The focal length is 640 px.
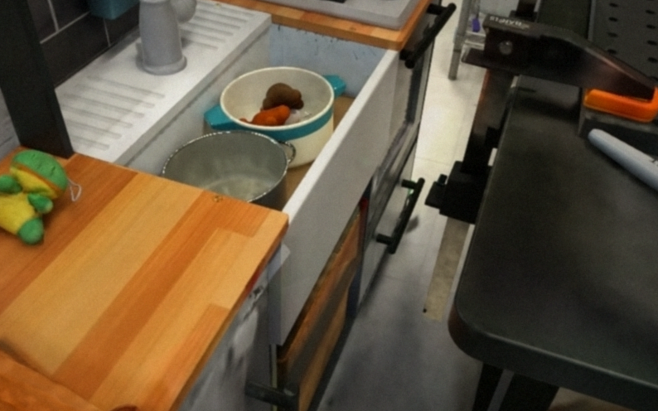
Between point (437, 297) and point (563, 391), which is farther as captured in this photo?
point (563, 391)

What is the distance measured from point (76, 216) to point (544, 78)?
1.163 feet

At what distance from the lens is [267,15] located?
78.3 centimetres

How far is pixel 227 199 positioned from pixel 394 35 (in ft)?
1.139

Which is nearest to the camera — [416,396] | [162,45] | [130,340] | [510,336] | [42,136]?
[510,336]

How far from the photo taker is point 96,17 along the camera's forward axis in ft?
2.179

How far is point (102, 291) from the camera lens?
44.7 centimetres

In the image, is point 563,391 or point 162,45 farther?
point 563,391

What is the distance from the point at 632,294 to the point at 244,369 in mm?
369

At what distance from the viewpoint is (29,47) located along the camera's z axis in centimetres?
48.8

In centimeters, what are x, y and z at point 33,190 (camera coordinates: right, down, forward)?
(-21.4, -1.1, 47.3)

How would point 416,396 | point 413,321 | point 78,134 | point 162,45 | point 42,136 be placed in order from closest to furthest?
1. point 42,136
2. point 78,134
3. point 162,45
4. point 416,396
5. point 413,321

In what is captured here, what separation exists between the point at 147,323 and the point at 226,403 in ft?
0.479

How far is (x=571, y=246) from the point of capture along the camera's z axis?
29.2 cm

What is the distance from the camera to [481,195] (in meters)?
0.416

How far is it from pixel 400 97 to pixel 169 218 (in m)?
0.585

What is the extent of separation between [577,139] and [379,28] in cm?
45.8

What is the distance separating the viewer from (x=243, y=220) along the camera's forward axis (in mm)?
507

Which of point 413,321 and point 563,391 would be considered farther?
point 413,321

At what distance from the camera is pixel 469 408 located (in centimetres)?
103.8

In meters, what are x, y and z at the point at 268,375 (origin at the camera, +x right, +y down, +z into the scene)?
(-0.060, 0.171, 0.644)

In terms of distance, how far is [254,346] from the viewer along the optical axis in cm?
57.1

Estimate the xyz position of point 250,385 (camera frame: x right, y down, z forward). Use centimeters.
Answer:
(-7.0, 16.1, 57.6)
